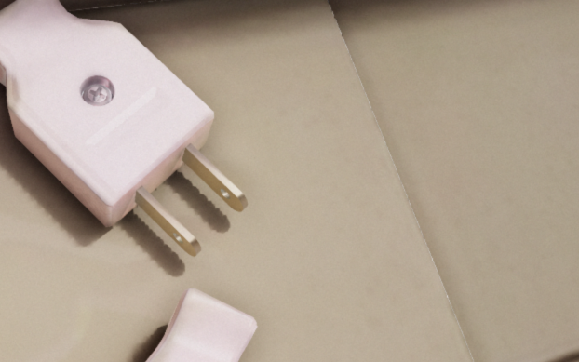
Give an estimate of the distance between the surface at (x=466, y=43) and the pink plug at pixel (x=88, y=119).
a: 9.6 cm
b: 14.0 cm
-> a
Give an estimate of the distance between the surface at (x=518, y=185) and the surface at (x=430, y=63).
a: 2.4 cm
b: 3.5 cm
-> b
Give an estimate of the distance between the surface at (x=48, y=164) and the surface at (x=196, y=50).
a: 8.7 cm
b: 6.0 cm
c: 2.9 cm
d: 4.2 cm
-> d
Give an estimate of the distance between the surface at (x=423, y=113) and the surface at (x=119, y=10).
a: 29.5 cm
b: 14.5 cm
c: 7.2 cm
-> c
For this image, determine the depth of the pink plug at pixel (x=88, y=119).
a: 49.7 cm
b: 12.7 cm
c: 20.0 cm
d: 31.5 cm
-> b
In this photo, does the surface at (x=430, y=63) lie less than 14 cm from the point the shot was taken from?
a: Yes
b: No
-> b
